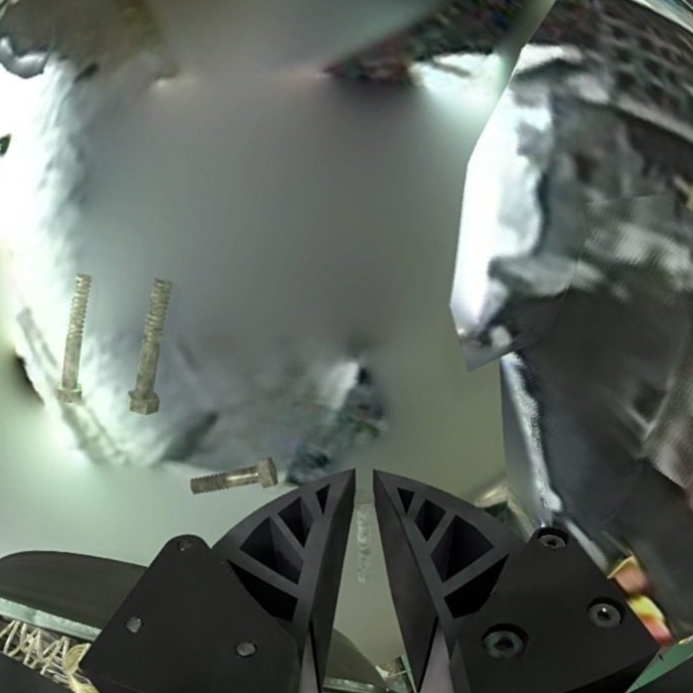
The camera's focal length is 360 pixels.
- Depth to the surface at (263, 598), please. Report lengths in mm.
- 52 mm
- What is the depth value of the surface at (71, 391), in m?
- 0.082 m
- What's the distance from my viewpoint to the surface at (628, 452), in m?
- 0.066 m
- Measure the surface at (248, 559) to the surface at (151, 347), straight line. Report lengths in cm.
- 5.9 cm
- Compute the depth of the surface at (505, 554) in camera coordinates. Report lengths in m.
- 0.054 m
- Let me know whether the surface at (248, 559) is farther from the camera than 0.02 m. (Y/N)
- Y
